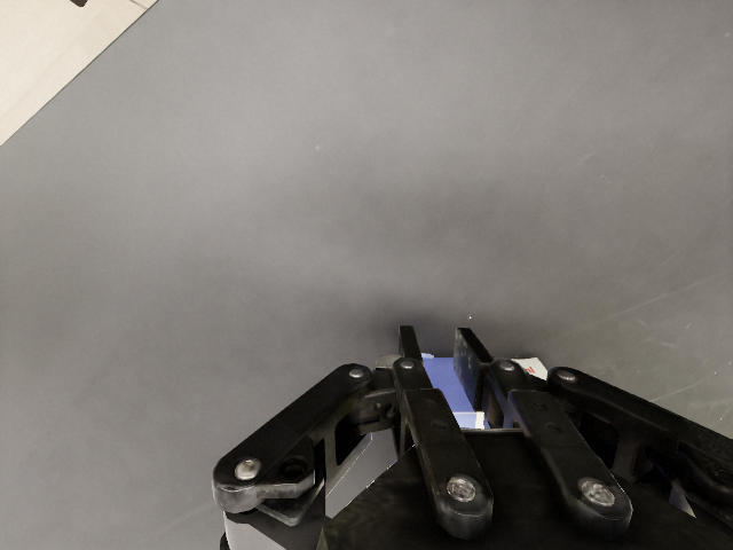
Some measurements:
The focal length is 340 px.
By how much, and which way, is the spot at pixel <182, 154> off to the side of the gripper? Measure in inches.
left 5.0 in
By how much, and which way, is the spot at pixel <436, 384> off to the side of the gripper? Measure in inches.
right 0.2 in
By how much, and which way, is the spot at pixel <83, 520> off to the side of the gripper? Measure in inches.
left 9.7 in
How deep is the spot at pixel <436, 384> relative to the fingertips, in the gripper's pointing direction? Measure in inches.
roughly 0.4 in
How much approach distance remains between the fingertips and the spot at pixel <83, 520>? Measure in inches.
roughly 1.8 in
Give the up/down error between the gripper's forward axis and the spot at pixel <182, 154>, measured in the wrist camera view. Measure in inches.
up 3.6 in
